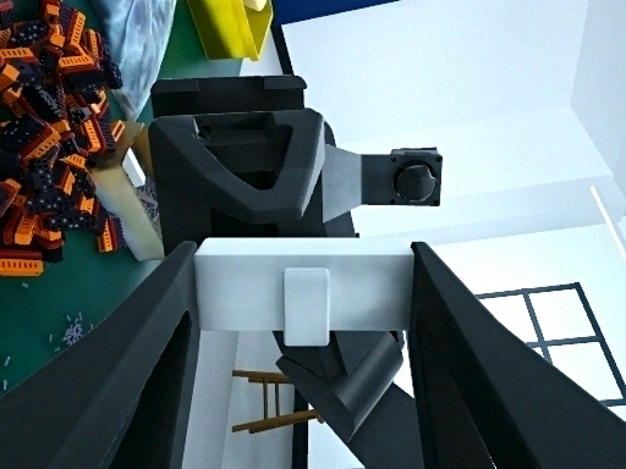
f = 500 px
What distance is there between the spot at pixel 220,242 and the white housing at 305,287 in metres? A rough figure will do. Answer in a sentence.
The estimated distance from the white housing at 305,287 to the spot at pixel 220,242 is 0.02 meters.
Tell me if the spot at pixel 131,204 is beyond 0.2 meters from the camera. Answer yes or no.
yes
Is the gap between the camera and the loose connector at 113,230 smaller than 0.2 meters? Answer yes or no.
no
